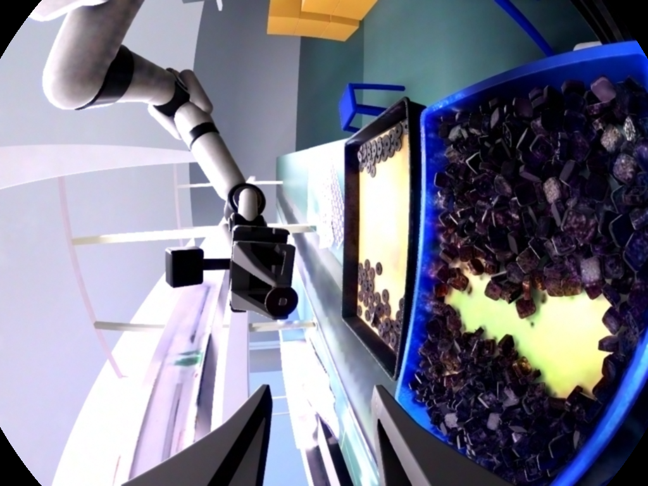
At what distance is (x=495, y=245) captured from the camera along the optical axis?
0.23 metres

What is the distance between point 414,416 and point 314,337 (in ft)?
3.74

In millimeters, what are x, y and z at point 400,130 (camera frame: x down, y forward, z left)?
(-205, 425, -139)

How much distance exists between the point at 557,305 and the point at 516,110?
0.604ft

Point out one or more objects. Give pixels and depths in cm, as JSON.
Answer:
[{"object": "black ring", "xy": [289, 293], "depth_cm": 21.2}, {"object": "white perforated sheet", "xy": [327, 226], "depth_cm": 98.3}]

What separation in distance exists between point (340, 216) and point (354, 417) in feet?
2.31

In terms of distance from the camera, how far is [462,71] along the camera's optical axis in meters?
1.01

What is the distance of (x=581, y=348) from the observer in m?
0.13

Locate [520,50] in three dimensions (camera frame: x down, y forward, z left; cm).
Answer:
(-81.6, 63.9, -83.4)

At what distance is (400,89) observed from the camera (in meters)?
1.58

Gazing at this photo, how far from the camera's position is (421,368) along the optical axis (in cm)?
35.7

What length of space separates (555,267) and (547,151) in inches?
3.97

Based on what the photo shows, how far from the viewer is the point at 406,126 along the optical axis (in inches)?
16.31

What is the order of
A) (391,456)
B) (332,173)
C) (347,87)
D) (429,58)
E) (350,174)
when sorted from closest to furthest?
(391,456)
(350,174)
(332,173)
(429,58)
(347,87)

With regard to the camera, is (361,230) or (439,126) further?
(361,230)

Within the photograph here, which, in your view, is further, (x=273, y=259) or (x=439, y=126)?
(x=439, y=126)

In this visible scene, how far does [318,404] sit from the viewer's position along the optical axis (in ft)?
3.68

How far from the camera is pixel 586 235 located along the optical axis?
12.6 cm
